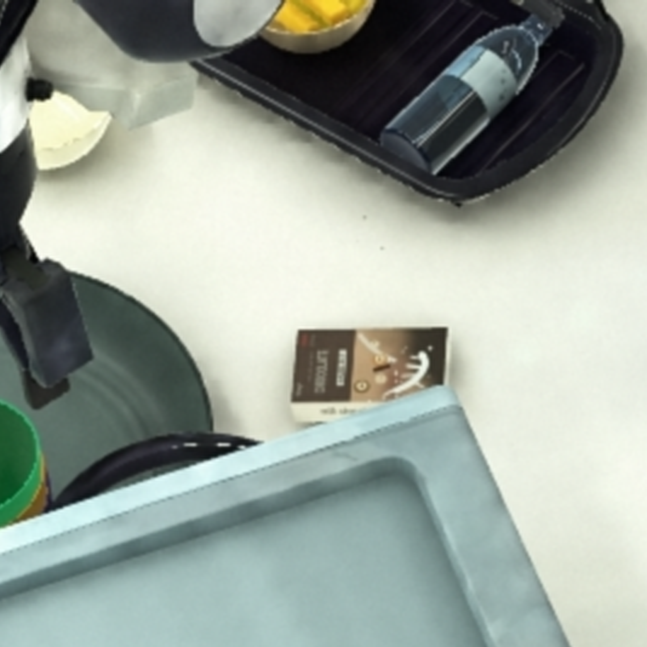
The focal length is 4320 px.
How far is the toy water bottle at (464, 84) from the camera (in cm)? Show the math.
Real size ≈ 3.6 cm
Edges: (448, 68), (496, 116)
Apparent size = √((496 - 448)² + (116 - 68)²) = 68 px
Depth = focal length × real size / apparent size = 4320 × 3.6 / 68 = 228.7 cm
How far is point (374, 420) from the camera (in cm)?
196.3
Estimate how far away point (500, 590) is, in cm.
189.6
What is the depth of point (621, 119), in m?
2.312
